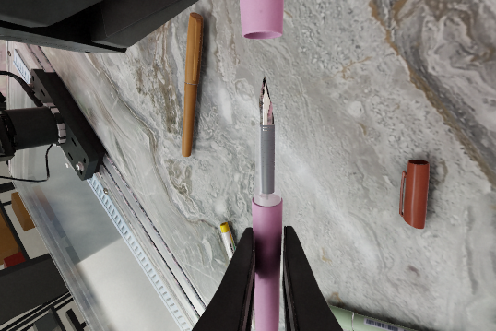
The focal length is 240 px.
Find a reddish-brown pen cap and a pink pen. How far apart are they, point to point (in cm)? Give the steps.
Reddish-brown pen cap: pixel (413, 213), depth ≈ 14.4 cm
Pink pen: pixel (265, 303), depth ≈ 10.1 cm
Gap in the image plane ≈ 9.6 cm
Depth gap = 14.4 - 10.1 = 4.3 cm
Straight-line distance = √(gap in the image plane² + depth gap²) = √(9.6² + 4.3²) = 10.5 cm
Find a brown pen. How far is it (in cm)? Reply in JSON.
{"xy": [188, 106], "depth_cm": 23.1}
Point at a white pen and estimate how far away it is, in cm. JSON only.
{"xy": [226, 230], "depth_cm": 25.1}
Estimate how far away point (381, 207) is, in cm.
16.6
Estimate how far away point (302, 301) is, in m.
0.062
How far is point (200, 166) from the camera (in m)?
0.261
